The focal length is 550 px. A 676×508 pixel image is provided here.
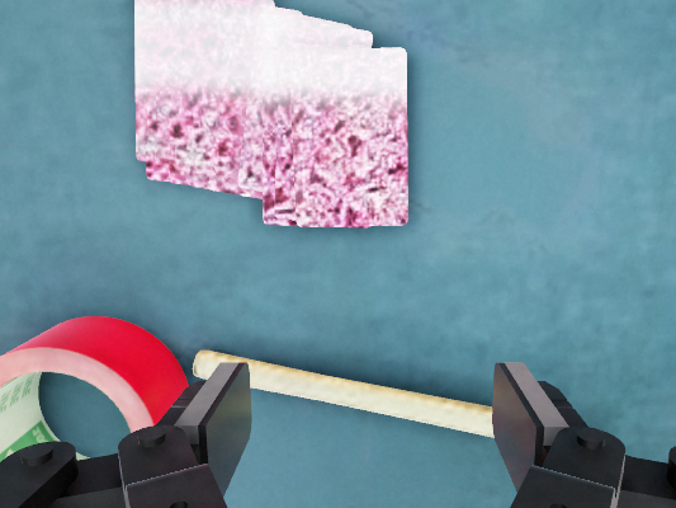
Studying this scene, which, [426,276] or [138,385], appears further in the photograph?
[426,276]

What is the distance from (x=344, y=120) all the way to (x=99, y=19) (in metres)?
0.133

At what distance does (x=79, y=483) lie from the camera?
0.101m

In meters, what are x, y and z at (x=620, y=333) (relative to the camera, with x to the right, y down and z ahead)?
(0.155, 0.043, 0.291)

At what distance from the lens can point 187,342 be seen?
0.309m

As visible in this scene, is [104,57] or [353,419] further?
[353,419]

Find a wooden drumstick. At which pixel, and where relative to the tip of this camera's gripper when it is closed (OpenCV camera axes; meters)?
(415, 410), offset (0.032, 0.045, 0.142)

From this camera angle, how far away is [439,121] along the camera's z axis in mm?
277

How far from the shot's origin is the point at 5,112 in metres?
0.291

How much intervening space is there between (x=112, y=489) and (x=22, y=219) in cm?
24.8

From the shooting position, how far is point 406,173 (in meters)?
0.272

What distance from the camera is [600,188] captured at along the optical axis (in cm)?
27.8

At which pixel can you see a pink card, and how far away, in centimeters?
(332, 168), 27.3 centimeters

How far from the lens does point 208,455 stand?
0.114 metres

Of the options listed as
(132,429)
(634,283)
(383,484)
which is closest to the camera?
(132,429)

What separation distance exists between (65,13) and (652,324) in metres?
0.345

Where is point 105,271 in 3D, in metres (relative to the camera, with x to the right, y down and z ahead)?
(-0.126, 0.009, 0.304)

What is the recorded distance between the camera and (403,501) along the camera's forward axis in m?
0.319

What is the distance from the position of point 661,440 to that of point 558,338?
0.086m
